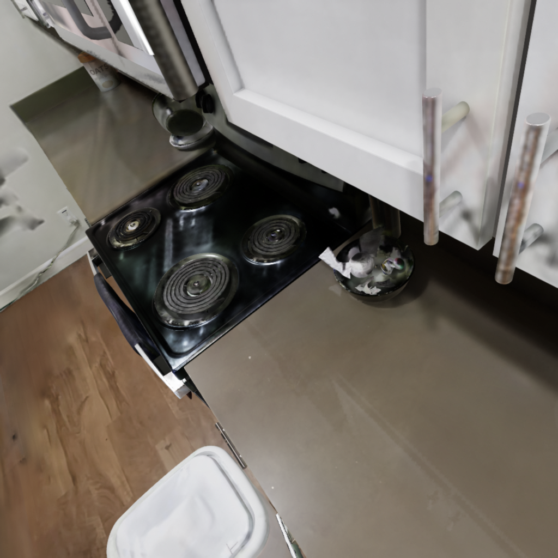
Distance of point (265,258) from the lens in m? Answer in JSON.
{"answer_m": 1.104}
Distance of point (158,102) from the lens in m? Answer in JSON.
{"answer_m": 1.456}
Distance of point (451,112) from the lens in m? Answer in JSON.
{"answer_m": 0.264}
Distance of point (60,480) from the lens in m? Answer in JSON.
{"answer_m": 1.836}
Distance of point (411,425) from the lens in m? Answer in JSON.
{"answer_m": 0.698}
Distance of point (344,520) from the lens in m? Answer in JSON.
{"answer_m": 0.636}
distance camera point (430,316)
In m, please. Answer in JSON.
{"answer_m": 0.822}
